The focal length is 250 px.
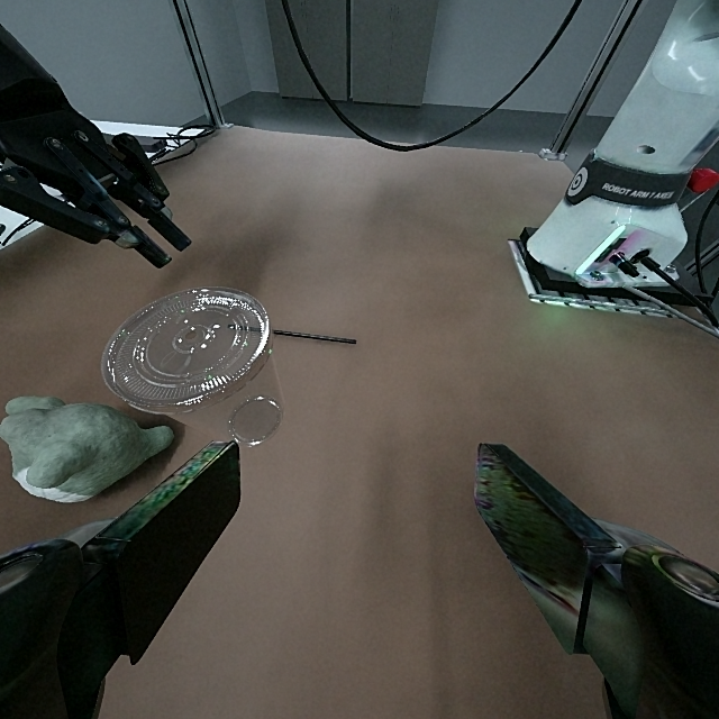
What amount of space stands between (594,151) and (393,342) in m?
0.389

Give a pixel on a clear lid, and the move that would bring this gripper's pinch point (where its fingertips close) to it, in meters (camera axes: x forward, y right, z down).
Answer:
(154, 375), offset (0.061, -0.121, -0.025)

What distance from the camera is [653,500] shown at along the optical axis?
249mm

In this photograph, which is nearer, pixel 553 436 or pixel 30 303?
pixel 553 436

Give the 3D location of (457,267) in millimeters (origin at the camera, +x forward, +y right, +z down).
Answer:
(465, 180, -168)

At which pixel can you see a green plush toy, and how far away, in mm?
(56, 446), 185 mm

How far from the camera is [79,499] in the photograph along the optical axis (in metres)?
0.217

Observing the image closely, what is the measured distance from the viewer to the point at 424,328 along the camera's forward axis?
1.228 feet

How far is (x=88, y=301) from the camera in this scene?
1.266 feet

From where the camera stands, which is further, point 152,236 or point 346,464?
point 152,236

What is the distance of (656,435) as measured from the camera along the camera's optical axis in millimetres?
289

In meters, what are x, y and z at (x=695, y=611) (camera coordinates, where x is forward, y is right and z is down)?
(0.029, 0.038, 0.029)

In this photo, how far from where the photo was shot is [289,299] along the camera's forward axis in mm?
402

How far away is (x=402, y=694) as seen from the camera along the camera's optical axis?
174 millimetres

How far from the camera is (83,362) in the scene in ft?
1.058

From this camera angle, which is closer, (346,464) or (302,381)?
(346,464)

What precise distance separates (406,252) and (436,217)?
0.547 feet

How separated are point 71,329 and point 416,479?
0.495 meters

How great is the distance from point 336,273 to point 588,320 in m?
0.409
